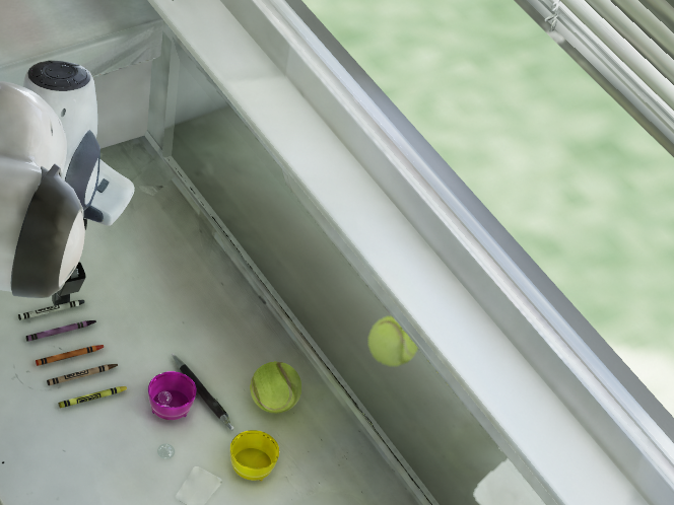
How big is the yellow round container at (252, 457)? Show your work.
Real size: about 6.1 cm
Edges: (241, 476), (264, 432)
Apparent size = sqrt((264 - 241)^2 + (476 - 432)^2) = 50 px
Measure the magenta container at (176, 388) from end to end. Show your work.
Real size: about 6.1 cm
Edges: (172, 371), (172, 419)
Apparent size = 419 - 371 = 48 px
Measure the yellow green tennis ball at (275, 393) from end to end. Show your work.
Real size: about 6.4 cm
Edges: (275, 361), (275, 413)
Apparent size = 413 - 361 = 52 px
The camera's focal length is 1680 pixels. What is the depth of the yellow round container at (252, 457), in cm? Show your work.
Depth = focal length * real size / apparent size = 1680 * 6.1 / 50 = 205.0 cm
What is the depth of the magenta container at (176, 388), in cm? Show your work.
Depth = focal length * real size / apparent size = 1680 * 6.1 / 48 = 213.5 cm
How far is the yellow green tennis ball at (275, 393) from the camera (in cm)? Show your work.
Depth = focal length * real size / apparent size = 1680 * 6.4 / 52 = 206.8 cm
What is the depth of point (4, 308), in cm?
214.1
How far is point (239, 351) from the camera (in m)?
2.130
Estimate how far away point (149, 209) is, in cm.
227.6
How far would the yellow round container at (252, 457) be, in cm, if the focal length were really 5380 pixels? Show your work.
Depth = focal length * real size / apparent size = 5380 * 6.1 / 50 = 656.4 cm
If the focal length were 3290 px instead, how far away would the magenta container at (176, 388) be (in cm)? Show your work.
Depth = focal length * real size / apparent size = 3290 * 6.1 / 48 = 418.1 cm
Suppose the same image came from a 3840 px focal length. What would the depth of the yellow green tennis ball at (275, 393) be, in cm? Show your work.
Depth = focal length * real size / apparent size = 3840 * 6.4 / 52 = 472.6 cm
